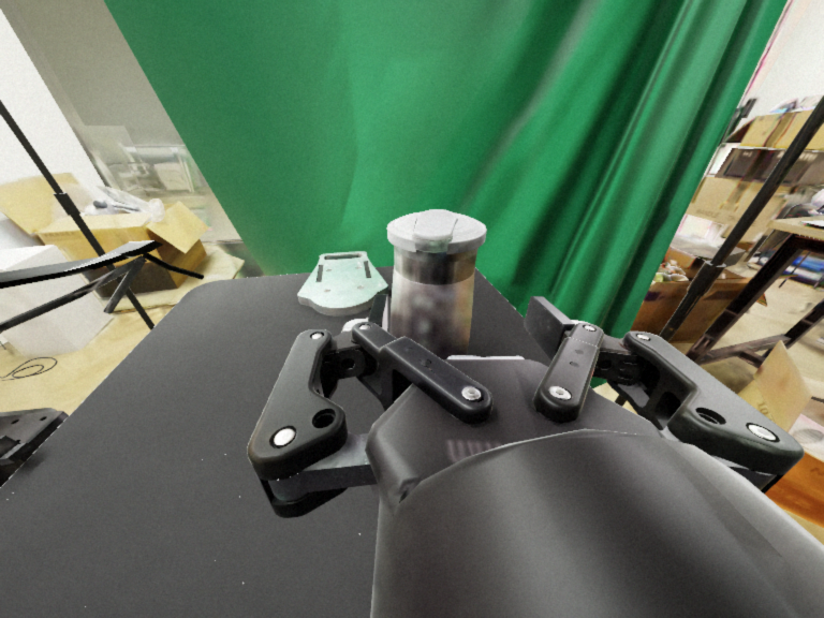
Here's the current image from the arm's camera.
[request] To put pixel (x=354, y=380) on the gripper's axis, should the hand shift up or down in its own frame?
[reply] In the gripper frame, pointing straight at pixel (x=354, y=380) requires the gripper to move down.
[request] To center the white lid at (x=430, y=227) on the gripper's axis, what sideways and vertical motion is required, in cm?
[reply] It's 1.1 cm left and 3.8 cm up.
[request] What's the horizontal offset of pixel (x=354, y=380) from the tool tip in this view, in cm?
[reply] 10.9 cm left, more or less.
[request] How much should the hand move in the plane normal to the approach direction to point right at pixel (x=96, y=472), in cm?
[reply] The sideways and vertical offset from the gripper's axis to pixel (x=96, y=472) is 36.2 cm left and 20.6 cm down.
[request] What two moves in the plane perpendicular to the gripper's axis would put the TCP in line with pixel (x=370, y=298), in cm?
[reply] Move the gripper 10.4 cm left and 14.3 cm down.
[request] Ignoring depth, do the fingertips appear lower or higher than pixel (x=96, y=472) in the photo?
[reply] In the photo, the fingertips appear higher than pixel (x=96, y=472).
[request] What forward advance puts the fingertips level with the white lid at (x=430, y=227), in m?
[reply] Around 0.057 m to go.
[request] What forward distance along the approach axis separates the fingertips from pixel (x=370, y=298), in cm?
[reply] Estimated 32.7 cm.
